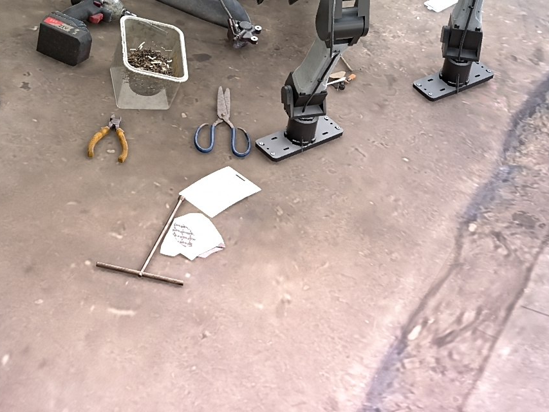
the blue handled scissors at (224, 103) depth value: 4.85 m
distance the white card at (228, 185) to the torn white packaging at (193, 229): 0.17 m
camera depth of the yellow handled cutting pliers at (115, 121): 4.73 m
Euclidean the blue handled scissors at (224, 103)–the yellow handled cutting pliers at (115, 121): 0.26 m
distance from camera to point (289, 349): 4.30 m
line length point (400, 76) to point (118, 396): 1.26 m
depth of the white card at (228, 185): 4.64 m
